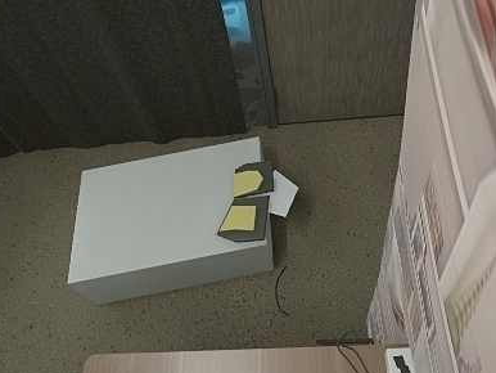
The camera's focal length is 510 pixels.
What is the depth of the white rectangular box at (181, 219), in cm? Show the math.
True size ~ 86.7 cm
Endpoints: (73, 241), (294, 197)
Size in pixels = sqrt((294 - 73)**2 + (241 - 197)**2) = 225 px
Depth = focal length * true size / size in pixels = 510 * 86.7 / 225 = 196.5 cm
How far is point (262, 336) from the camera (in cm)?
203.5
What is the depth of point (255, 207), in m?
1.951
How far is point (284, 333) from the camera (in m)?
2.033
